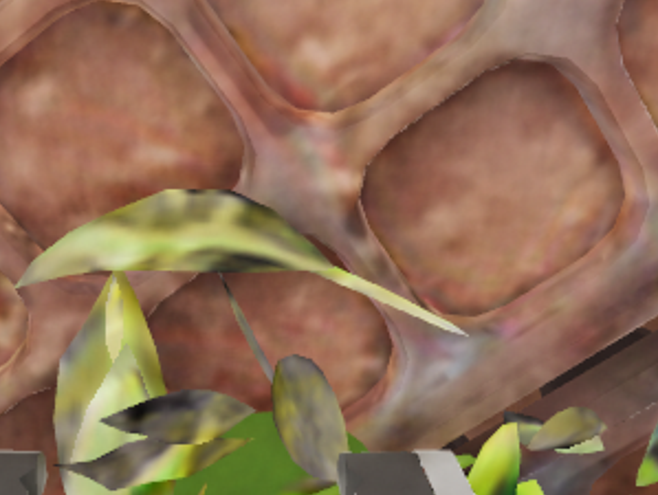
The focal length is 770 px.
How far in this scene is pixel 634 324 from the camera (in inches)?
5.20

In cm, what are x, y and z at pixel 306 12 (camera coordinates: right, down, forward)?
(-0.3, -3.2, 10.7)

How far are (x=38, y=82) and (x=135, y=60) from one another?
0.046ft

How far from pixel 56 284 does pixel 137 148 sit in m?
0.02

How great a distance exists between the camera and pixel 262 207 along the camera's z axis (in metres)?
0.11

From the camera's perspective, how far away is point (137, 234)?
0.11m

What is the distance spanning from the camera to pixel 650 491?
14.4cm

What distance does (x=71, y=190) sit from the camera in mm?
109

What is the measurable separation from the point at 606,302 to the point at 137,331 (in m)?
0.07

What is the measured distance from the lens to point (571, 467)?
0.14 m

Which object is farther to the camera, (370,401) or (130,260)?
(370,401)

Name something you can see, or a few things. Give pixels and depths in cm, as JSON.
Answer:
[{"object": "long thin leaf", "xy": [210, 238], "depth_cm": 10.9}]

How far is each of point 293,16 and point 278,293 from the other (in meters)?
0.04

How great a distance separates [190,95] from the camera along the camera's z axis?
0.11 meters

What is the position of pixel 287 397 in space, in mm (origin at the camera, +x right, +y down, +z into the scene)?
(-6, 21, 107)

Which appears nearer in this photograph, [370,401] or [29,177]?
[29,177]

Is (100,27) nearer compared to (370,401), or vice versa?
(100,27)

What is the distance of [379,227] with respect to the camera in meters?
0.12
